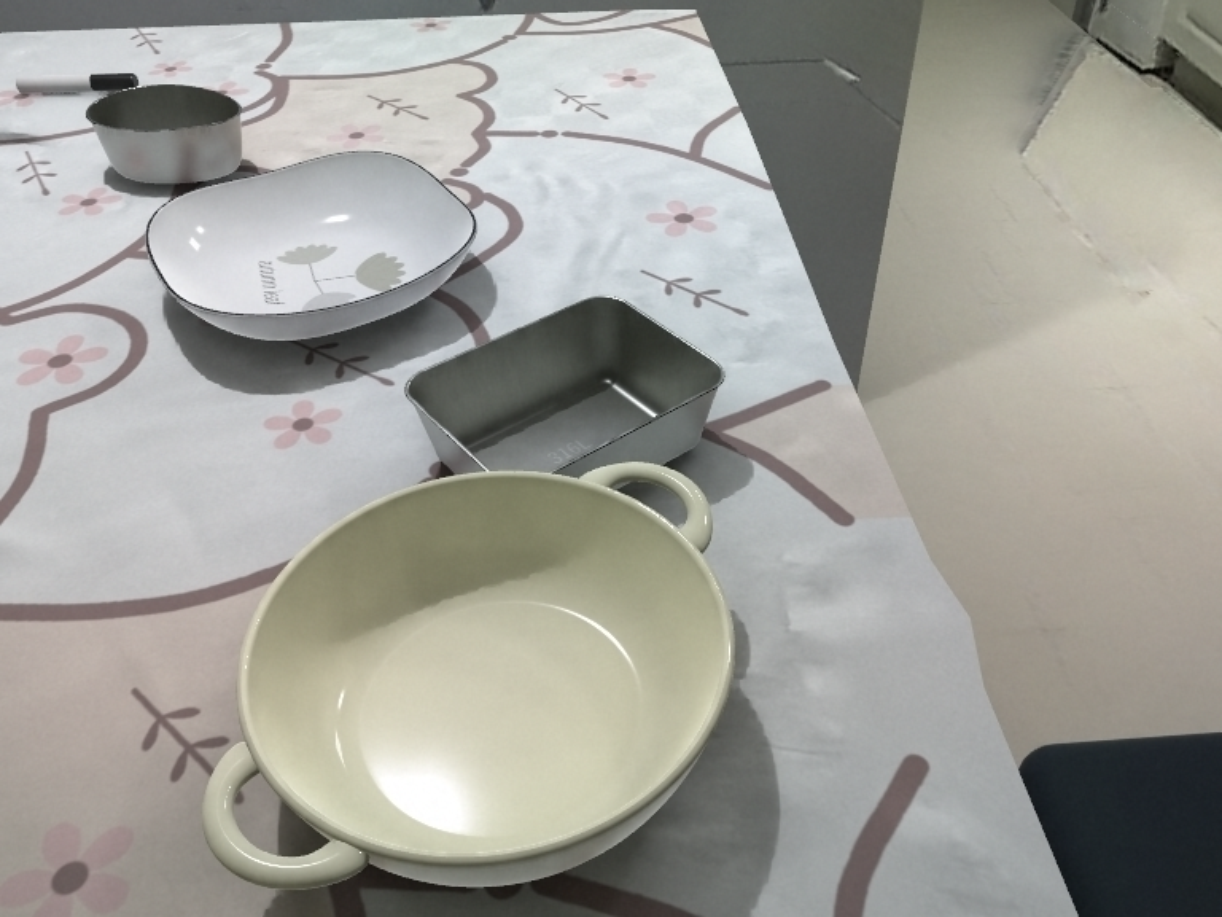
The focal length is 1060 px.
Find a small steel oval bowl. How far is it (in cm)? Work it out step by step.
Position in the image: (188, 117)
Edge pixels: (97, 133), (241, 133)
Span in the image = 241 − 97 = 144 px
Real span ≈ 9.9 cm
Depth = focal length × real span / span in the image = 1060 × 9.9 / 144 = 72.9 cm
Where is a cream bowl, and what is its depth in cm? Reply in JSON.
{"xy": [605, 661], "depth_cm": 42.7}
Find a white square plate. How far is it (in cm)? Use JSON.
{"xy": [393, 218], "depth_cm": 70.0}
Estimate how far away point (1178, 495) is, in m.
1.591
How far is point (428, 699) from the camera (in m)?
0.414
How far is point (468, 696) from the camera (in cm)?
41.5
